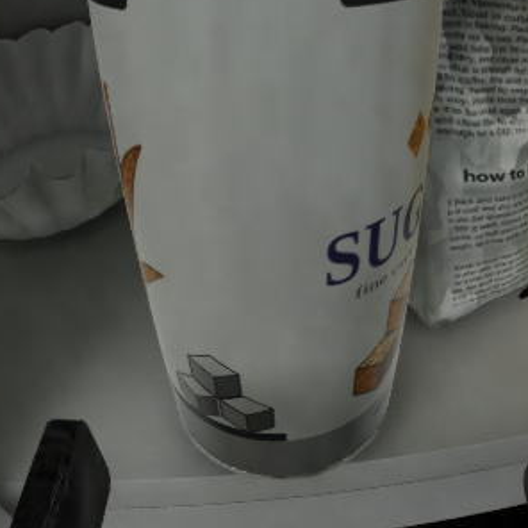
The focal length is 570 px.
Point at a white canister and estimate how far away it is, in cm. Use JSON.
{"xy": [293, 163], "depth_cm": 9.9}
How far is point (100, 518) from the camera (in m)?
0.099
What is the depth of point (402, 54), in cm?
9.5
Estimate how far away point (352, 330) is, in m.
0.135
